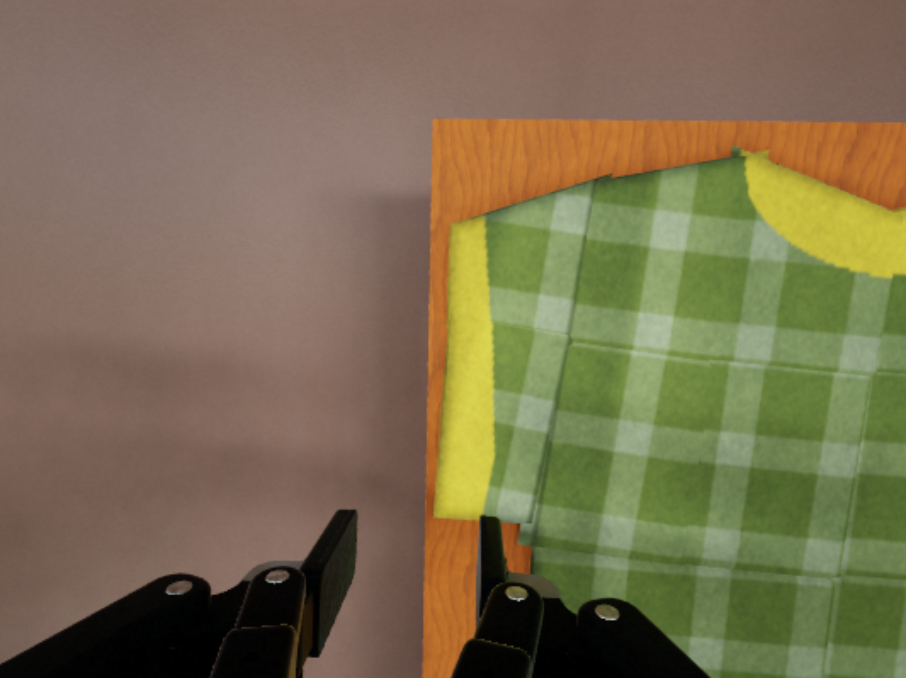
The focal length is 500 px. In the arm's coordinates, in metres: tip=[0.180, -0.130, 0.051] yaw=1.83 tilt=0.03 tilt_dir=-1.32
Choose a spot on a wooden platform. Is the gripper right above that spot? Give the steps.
Wooden platform: at (476, 172)
Spot straight below the gripper: (436, 478)
Gap right in the image ≈ 0.010 m
Gap up in the image ≈ 0.127 m
Image right, in the arm's axes = (cos(yaw), sin(yaw)) = (cos(1.83), sin(1.83)) = (-0.256, 0.967)
Image up, in the arm's axes = (-sin(yaw), cos(yaw)) = (-0.967, -0.256)
Move = gap right × image right + gap up × image up = 0.010 × (-0.256, 0.967) + 0.127 × (-0.967, -0.256) = (-0.125, -0.023) m
Goal = tip + move = (0.180, -0.130) + (-0.125, -0.023) = (0.055, -0.153) m
Length of the move = √((-0.125)² + (-0.023)²) = 0.127 m
Lined up (within 0.02 m)? 0.127 ≥ 0.02, so no
